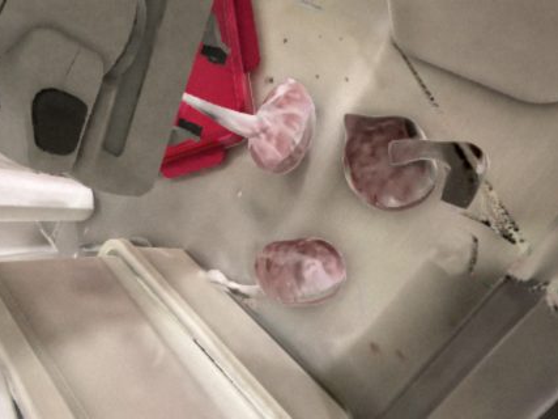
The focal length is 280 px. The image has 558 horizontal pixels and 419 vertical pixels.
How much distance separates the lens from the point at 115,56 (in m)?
0.137

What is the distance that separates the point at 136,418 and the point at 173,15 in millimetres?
250

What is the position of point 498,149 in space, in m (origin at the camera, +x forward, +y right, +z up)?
(0.273, 0.201, 0.055)

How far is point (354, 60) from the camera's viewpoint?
0.322 metres

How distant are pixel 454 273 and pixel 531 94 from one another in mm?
166

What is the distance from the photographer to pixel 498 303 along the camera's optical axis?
0.827 ft

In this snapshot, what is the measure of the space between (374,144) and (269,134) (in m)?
0.100

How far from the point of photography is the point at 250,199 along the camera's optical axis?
1.191 feet

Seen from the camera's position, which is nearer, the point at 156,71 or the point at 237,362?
the point at 156,71

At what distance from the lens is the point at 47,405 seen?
13.3 centimetres

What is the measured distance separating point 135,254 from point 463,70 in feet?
1.181

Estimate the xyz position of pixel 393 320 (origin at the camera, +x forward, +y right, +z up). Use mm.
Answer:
(299, 118, -114)

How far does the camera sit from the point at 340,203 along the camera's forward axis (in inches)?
12.68

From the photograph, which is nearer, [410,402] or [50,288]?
[50,288]

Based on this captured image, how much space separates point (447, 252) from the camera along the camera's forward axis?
284 millimetres

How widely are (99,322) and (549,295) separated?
1.040ft

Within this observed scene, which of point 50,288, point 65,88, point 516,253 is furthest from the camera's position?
point 516,253

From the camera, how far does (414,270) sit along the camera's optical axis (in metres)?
0.294

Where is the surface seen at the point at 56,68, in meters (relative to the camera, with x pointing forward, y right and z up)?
(0.120, -0.099, 0.063)

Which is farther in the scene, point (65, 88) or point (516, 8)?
point (516, 8)

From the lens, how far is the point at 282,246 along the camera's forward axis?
291mm

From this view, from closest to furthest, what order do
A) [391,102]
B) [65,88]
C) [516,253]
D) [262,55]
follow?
[65,88]
[516,253]
[391,102]
[262,55]

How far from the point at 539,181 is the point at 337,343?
244 mm
